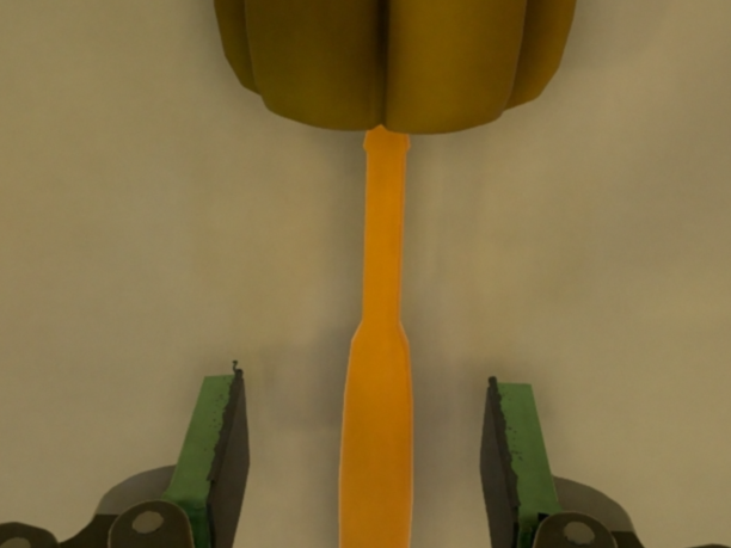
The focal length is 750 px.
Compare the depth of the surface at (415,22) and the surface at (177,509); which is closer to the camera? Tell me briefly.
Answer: That's the surface at (415,22).
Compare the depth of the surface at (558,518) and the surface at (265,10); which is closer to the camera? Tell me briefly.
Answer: That's the surface at (265,10).
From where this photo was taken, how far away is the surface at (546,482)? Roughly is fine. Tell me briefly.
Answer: I'd estimate 13 centimeters.
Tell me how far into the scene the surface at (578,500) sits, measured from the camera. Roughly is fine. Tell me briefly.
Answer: It's roughly 13 centimeters from the lens.
